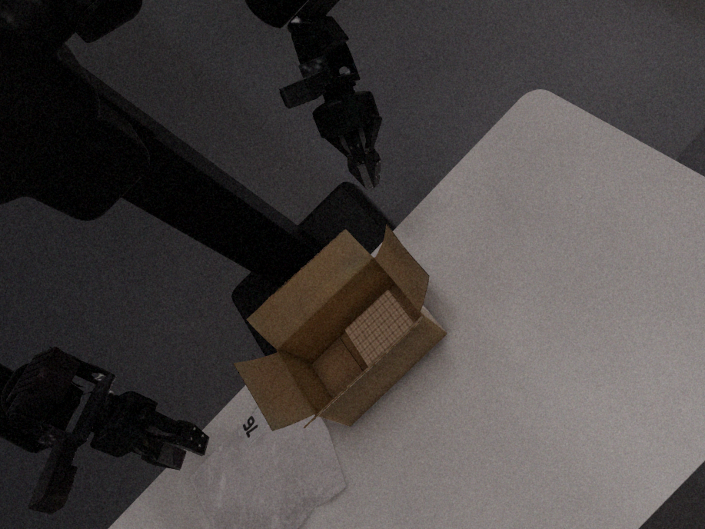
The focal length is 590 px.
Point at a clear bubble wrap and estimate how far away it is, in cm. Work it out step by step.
Pixel: (241, 500)
Edges: (212, 528), (325, 424)
Size in the image = sqrt((325 - 212)^2 + (528 - 424)^2) = 154 px
True size ≈ 26.1 cm
Depth = focal length * true size / size in the image = 590 * 26.1 / 154 = 100.0 cm
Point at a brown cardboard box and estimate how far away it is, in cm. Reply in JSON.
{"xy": [335, 299], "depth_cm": 96.9}
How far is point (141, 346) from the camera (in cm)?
245.0
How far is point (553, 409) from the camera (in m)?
0.84
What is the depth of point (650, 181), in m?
0.91
